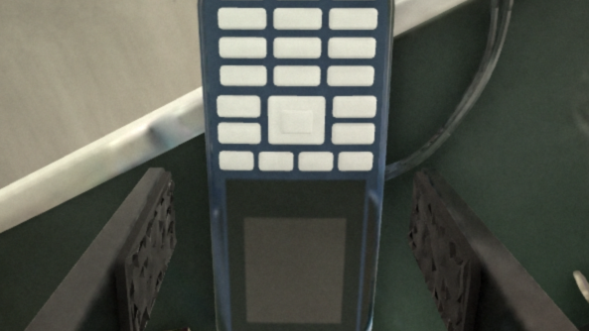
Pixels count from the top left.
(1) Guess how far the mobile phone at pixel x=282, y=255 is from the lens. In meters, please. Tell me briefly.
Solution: Depth: 0.17 m.
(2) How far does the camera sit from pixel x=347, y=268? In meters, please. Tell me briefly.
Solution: Estimated at 0.18 m.
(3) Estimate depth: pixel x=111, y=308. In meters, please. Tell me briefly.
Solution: The camera is 0.11 m from pixel x=111, y=308.
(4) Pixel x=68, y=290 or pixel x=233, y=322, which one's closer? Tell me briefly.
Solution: That's pixel x=68, y=290.
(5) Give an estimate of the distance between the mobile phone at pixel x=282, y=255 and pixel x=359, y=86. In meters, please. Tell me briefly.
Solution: 0.05 m
